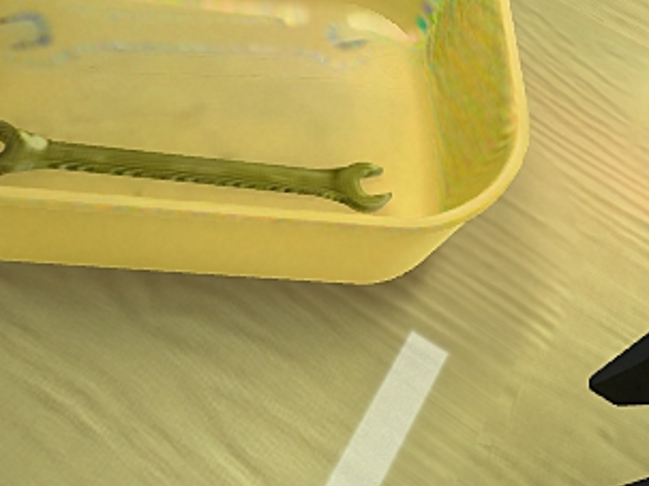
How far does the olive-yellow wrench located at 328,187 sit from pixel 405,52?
3.4 inches
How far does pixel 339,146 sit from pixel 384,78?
1.8 inches
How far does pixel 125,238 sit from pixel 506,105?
5.5 inches
